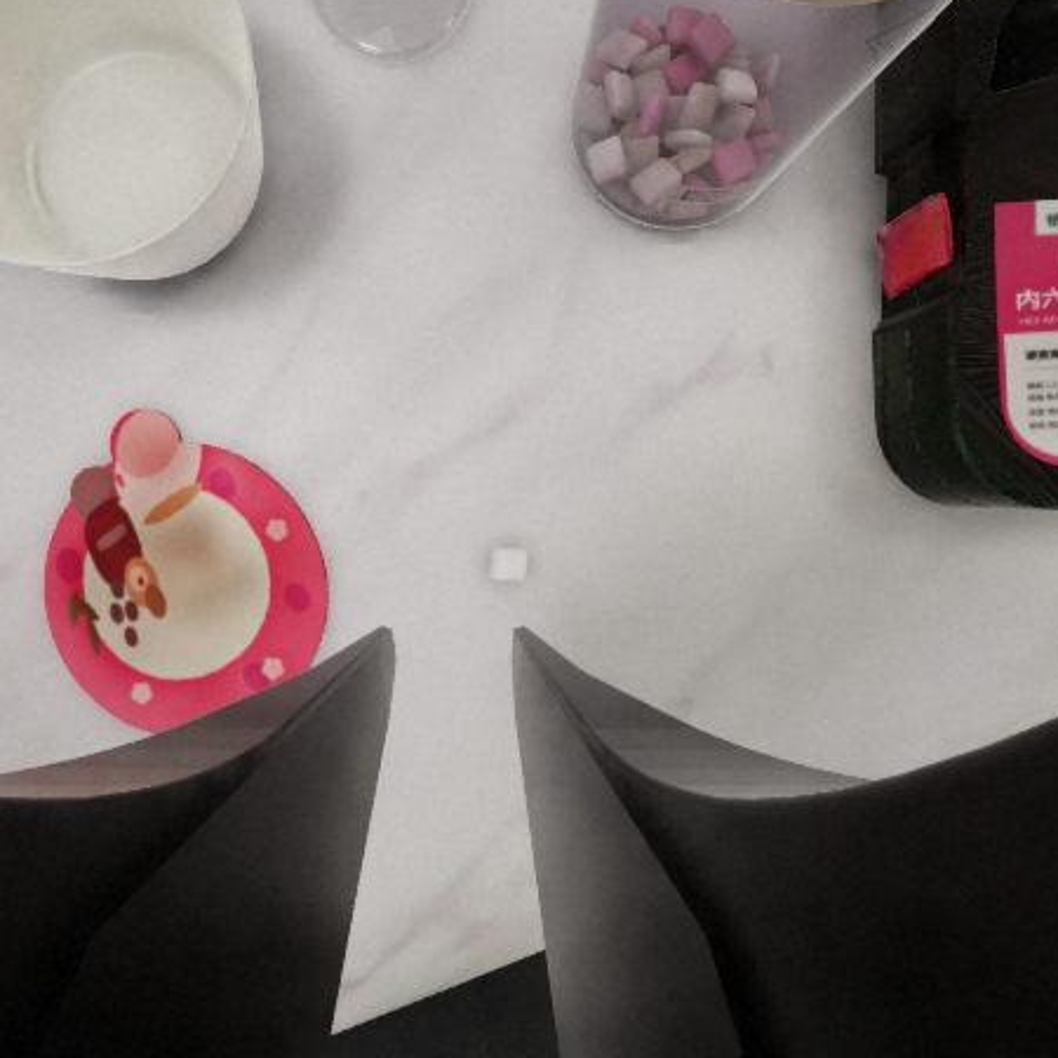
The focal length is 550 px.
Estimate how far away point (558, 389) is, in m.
0.217
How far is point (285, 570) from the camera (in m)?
0.216
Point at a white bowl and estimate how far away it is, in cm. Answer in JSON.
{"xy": [135, 168], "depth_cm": 21.4}
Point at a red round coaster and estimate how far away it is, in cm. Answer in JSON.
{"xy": [151, 619], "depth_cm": 21.7}
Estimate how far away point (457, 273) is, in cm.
21.7
